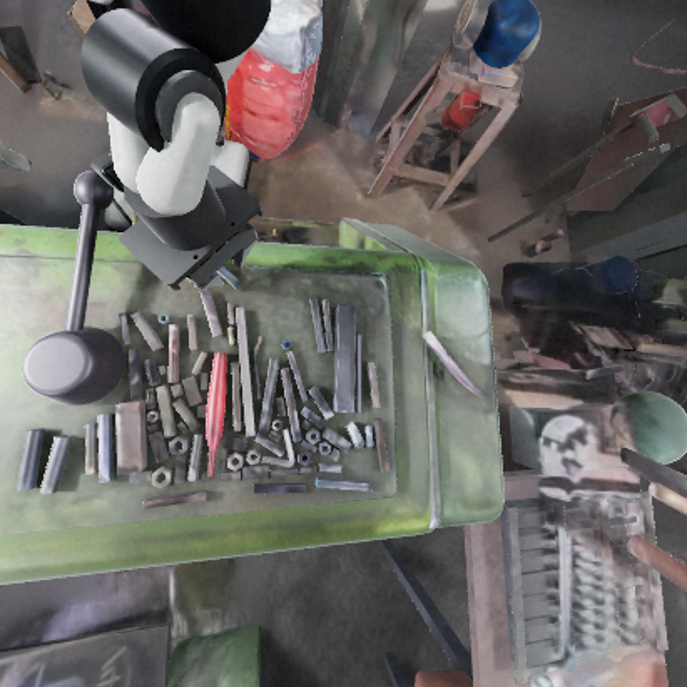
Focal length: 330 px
What's the distance from my viewpoint to the headstock lever seen at (x=79, y=378)?
Answer: Around 310 millimetres
What's the distance from my viewpoint to the dark steel bar seen at (x=345, y=350)?
Answer: Around 394 millimetres
What's the distance from my viewpoint to the point at (x=132, y=463)?
Answer: Around 345 millimetres
What's the distance from my viewpoint to the pale green tray seen at (x=126, y=542)?
Answer: Around 366 millimetres
